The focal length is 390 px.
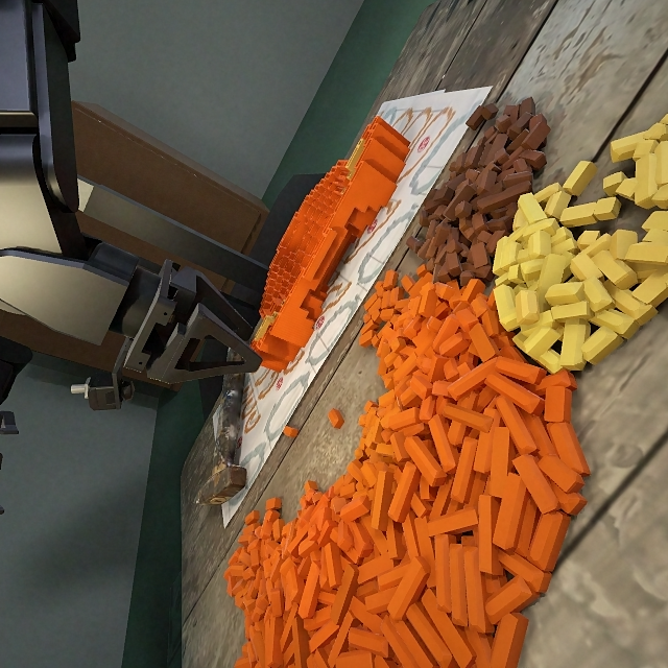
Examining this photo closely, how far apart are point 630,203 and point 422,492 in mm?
160

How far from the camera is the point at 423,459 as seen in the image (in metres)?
0.185

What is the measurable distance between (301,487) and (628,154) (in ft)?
0.922

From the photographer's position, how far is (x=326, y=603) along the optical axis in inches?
8.46

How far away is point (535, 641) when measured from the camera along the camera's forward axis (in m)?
0.139

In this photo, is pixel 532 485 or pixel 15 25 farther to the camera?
pixel 15 25

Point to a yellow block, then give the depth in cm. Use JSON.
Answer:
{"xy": [604, 209], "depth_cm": 16.8}

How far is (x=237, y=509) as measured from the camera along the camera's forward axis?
37.3cm

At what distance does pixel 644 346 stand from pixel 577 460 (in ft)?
0.164

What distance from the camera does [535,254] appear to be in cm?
18.0

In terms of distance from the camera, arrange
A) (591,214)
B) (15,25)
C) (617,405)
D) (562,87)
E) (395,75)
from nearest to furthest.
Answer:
(617,405) < (591,214) < (562,87) < (15,25) < (395,75)

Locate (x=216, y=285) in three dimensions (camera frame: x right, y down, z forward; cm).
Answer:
(-63.0, -26.1, 207.2)

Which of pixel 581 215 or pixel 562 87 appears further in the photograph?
pixel 562 87

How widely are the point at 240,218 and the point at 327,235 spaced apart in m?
1.757

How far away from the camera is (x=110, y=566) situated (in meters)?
1.702

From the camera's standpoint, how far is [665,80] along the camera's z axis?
175mm

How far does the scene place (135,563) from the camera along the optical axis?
5.803 feet

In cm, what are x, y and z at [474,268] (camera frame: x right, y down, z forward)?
(8.0, -3.7, 21.9)
